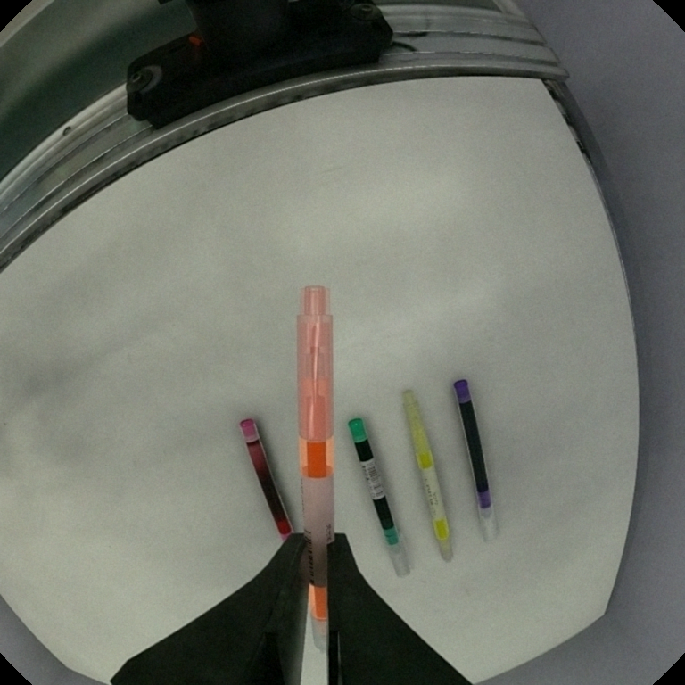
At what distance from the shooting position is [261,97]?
179 millimetres

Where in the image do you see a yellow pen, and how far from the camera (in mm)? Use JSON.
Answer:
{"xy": [439, 516], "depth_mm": 196}

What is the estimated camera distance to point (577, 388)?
20.2 cm

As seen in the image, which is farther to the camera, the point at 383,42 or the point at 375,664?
the point at 383,42

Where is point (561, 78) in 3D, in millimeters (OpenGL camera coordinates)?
(220, 265, -185)

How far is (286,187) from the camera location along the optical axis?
0.185 meters

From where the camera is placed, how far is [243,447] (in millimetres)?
198

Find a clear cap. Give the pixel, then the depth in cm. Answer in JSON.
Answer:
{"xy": [398, 552], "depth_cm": 19.6}

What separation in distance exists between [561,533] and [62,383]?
466 mm

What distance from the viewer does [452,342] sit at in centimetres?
19.6

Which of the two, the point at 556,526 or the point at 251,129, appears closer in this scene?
the point at 251,129

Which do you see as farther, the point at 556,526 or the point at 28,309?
the point at 556,526

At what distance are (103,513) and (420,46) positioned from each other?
487 mm

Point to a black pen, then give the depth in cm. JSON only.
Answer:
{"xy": [476, 452], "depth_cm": 19.2}

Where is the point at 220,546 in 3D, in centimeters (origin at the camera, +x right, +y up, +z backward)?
(-9.7, -16.2, -20.5)

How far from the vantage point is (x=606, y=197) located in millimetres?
202

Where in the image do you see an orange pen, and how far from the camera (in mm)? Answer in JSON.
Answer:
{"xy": [314, 499], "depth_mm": 86}

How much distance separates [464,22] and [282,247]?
0.284m

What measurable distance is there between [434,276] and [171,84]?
0.232 metres

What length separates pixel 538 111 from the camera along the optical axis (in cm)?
18.3

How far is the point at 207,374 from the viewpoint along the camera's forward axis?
193 mm
